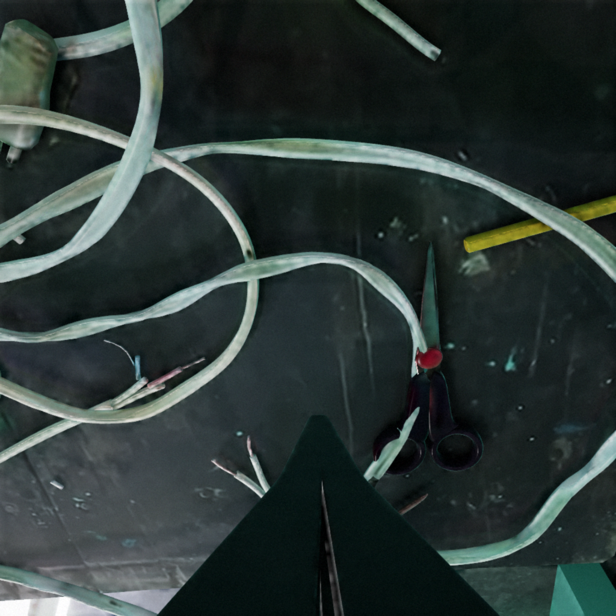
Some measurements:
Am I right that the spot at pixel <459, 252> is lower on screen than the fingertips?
No

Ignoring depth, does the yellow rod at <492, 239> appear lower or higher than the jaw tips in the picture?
Higher

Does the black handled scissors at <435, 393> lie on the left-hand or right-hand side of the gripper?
Right

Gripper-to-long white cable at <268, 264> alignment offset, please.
20 mm to the left, 16 mm up

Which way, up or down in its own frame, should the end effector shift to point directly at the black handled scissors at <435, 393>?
Down

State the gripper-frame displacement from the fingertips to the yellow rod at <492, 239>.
73 mm to the right, 26 mm up, 86 mm forward

